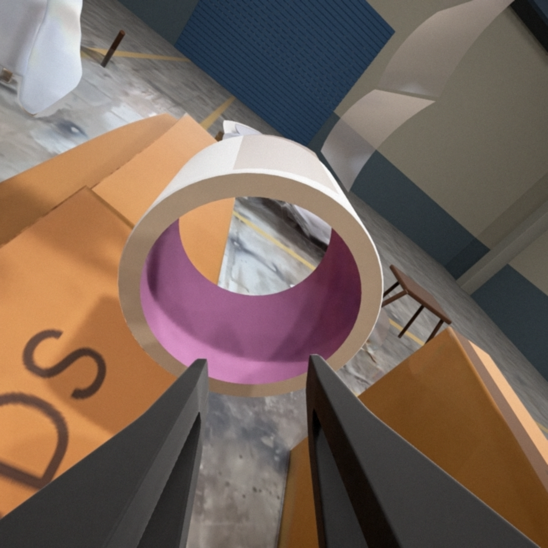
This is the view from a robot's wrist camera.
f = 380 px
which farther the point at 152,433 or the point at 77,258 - the point at 77,258
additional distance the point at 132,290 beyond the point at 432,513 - 94 mm
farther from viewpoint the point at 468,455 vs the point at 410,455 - the point at 468,455
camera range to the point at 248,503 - 1105 mm
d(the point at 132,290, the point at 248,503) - 1171 mm
